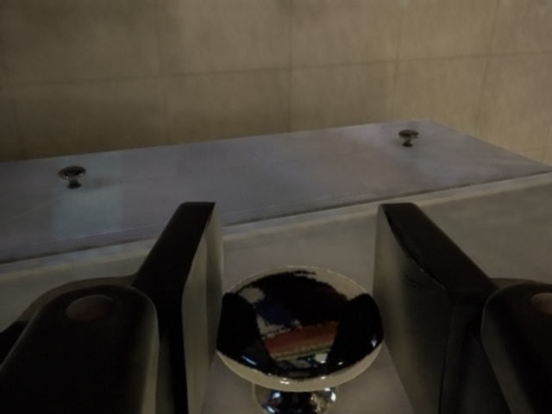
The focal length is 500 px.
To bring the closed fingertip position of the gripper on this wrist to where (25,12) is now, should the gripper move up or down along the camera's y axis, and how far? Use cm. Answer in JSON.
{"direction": "up", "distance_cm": 28.9}

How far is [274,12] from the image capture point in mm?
848

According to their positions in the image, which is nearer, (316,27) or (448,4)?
(316,27)

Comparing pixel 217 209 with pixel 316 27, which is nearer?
pixel 217 209

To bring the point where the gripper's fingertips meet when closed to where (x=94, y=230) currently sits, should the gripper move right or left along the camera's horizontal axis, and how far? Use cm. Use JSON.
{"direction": "left", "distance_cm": 18.5}

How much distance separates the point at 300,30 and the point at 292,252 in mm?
802

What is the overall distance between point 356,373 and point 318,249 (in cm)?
7.0

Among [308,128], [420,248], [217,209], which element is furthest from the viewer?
[308,128]

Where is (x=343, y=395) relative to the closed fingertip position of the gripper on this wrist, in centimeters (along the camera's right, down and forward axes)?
(0.8, 2.7, 0.2)

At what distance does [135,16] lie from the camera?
771mm

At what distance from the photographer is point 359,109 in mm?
984

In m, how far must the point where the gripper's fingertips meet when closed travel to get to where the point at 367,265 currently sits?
0.051

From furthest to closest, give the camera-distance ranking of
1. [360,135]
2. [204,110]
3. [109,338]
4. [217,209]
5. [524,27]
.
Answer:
[524,27], [204,110], [360,135], [217,209], [109,338]

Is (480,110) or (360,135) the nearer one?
(360,135)

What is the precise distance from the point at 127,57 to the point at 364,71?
1.444 feet

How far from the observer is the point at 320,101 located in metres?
0.946

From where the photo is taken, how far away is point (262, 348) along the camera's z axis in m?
0.077

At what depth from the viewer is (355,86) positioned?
962mm

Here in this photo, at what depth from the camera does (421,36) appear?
97.2cm

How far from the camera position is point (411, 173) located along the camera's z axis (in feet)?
2.113

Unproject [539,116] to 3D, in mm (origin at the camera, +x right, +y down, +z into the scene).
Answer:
(624, -213, 1175)

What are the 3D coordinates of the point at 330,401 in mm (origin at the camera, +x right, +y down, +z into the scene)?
(10, 36, 91)

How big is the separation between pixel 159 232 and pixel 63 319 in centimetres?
46.5

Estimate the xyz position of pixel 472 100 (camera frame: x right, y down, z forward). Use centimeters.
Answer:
(42.7, -23.2, 108.1)

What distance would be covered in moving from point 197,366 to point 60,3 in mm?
796

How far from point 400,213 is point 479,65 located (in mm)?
1096

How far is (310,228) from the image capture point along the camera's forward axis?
0.525 feet
